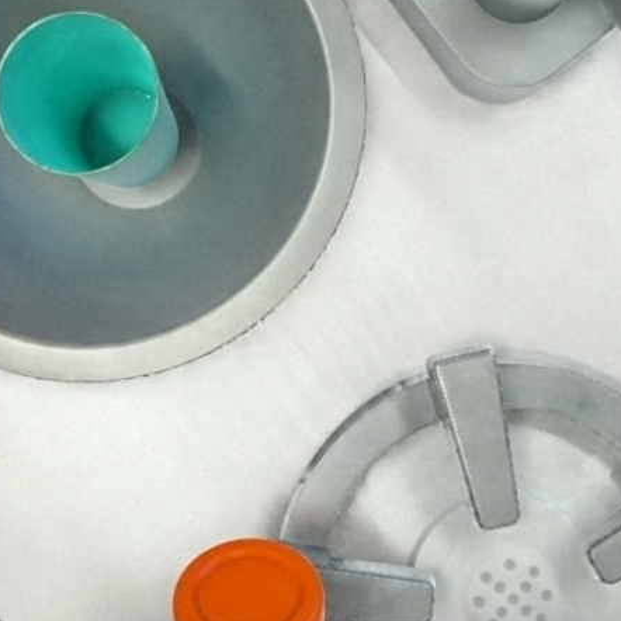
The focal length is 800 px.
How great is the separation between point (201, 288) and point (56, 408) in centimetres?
6.0

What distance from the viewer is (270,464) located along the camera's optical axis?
9.43 inches

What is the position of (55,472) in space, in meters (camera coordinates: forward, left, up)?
(0.239, 0.076, -0.048)

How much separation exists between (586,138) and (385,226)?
6.6 cm

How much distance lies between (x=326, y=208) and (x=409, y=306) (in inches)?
1.51

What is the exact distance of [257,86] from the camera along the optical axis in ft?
0.922

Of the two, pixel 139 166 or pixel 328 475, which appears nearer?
pixel 328 475

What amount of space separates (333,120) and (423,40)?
0.036 metres

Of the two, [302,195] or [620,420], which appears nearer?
[620,420]

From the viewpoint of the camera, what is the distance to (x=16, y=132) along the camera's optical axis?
237mm

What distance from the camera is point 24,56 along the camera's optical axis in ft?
0.780

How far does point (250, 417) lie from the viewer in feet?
0.784

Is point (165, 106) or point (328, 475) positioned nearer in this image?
point (328, 475)

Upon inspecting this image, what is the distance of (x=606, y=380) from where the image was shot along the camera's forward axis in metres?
0.239

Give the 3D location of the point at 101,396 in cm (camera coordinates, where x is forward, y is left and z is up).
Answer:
(23.9, 6.2, -2.6)

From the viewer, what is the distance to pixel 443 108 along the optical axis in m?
0.237

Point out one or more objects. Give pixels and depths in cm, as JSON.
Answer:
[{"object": "teal cup", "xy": [113, 127], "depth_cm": 29.5}]

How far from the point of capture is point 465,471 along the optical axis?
214 millimetres
